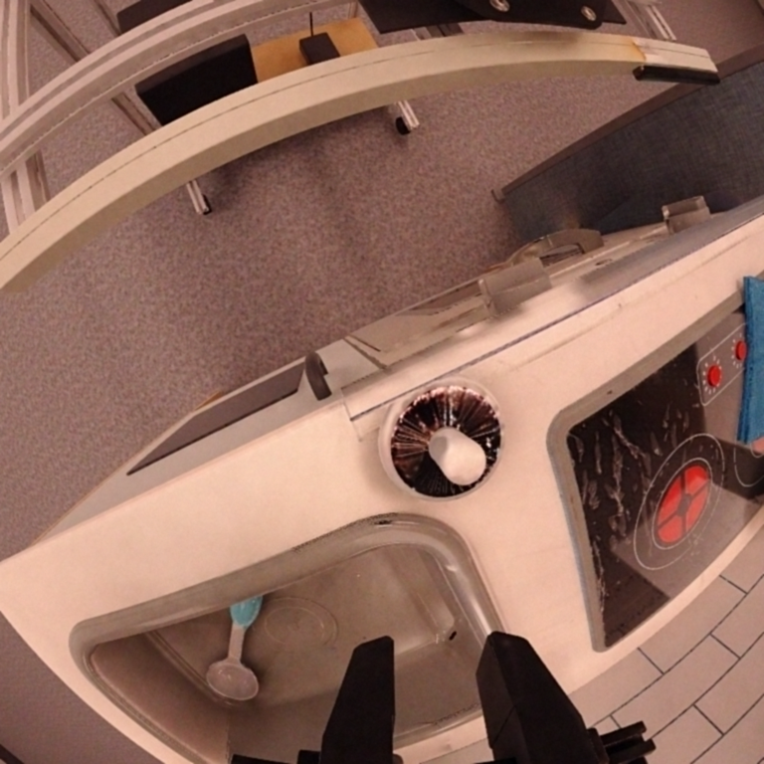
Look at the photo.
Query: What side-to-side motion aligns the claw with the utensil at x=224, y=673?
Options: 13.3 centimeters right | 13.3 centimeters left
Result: 13.3 centimeters left
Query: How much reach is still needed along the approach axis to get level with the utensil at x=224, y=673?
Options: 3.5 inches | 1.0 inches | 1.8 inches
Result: 3.5 inches
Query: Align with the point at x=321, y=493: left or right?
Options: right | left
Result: left
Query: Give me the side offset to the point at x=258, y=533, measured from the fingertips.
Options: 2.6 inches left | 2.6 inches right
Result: 2.6 inches left
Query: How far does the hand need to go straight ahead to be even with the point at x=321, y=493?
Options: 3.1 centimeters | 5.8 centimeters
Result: 5.8 centimeters
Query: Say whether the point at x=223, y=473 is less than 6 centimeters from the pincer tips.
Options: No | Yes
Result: No
